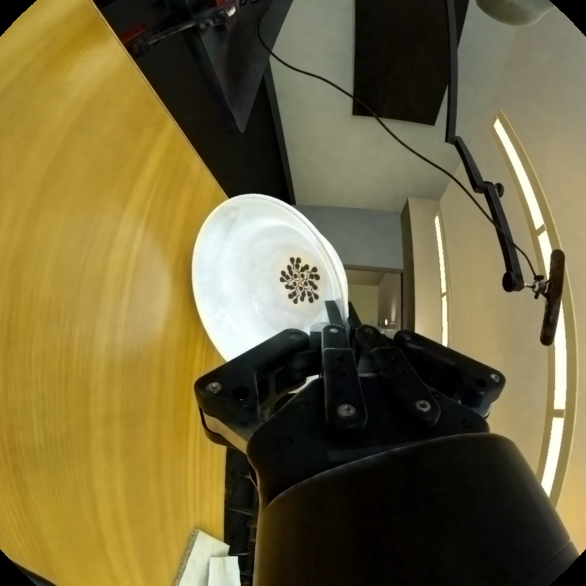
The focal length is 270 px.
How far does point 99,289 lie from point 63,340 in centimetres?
3.9

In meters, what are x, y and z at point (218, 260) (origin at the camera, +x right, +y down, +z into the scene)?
(-0.064, -0.028, 0.222)

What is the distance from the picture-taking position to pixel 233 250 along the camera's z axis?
223 millimetres

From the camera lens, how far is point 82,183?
10.6 centimetres

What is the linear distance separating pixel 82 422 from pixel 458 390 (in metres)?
0.198

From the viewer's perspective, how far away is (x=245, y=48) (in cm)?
28.2

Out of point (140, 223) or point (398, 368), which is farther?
point (140, 223)

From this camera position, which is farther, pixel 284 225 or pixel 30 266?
pixel 284 225

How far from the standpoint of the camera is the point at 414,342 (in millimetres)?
118

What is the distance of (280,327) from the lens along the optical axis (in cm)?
24.8

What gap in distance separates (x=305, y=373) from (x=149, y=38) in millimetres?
331

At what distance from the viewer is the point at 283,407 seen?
8.3 centimetres

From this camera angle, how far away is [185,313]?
23.9 centimetres

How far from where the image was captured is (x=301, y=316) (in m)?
0.241

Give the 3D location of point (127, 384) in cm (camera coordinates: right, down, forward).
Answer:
(-11.7, 6.5, 15.8)

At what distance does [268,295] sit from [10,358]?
21.4 centimetres

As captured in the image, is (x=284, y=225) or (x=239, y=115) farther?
(x=239, y=115)
